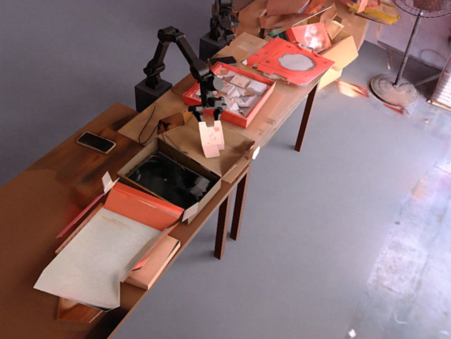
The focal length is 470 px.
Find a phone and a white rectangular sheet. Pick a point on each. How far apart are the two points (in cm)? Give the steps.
Phone: pixel (93, 144), depth ≈ 211.7 cm
White rectangular sheet: pixel (126, 235), depth ≈ 177.9 cm
Difference across the image ≈ 44.4 cm
Depth difference = 211.7 − 177.9 = 33.8 cm
Distance = √(difference across the image² + depth difference²) = √(44.4² + 33.8²) = 55.8 cm
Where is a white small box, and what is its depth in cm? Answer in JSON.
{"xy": [260, 88], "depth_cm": 250.8}
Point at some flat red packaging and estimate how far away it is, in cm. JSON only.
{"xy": [298, 68], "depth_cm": 276.4}
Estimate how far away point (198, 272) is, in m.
2.57
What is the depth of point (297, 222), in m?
2.92
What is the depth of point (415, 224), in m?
3.05
